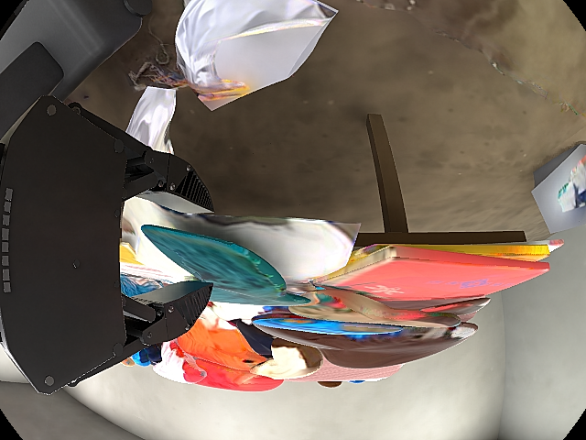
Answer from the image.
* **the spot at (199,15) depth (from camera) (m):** 0.33
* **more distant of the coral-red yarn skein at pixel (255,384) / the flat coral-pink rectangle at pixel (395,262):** coral-red yarn skein
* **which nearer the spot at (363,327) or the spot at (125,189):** spot at (125,189)
